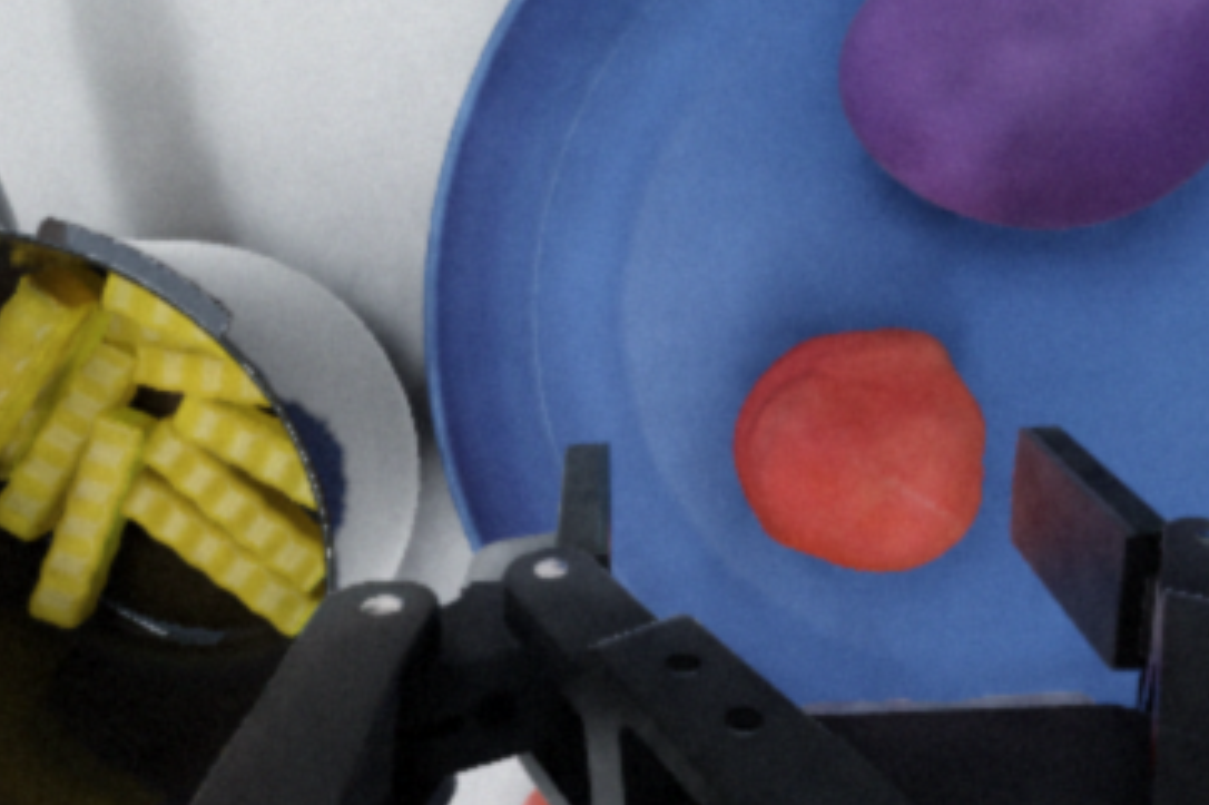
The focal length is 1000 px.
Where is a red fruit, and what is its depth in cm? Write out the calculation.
Location: (866, 412)
Edges: (732, 449), (985, 449)
Size in the image = 985 − 732 = 253 px
True size ≈ 5.1 cm
Depth = focal length × true size / size in the image = 1000 × 5.1 / 253 = 20.2 cm
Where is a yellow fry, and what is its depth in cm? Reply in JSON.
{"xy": [101, 318], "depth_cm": 22.0}
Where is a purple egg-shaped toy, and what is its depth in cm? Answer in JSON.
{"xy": [1157, 71], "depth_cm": 16.9}
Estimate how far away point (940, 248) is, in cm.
23.3
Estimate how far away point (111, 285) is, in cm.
21.2
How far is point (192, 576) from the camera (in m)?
0.245
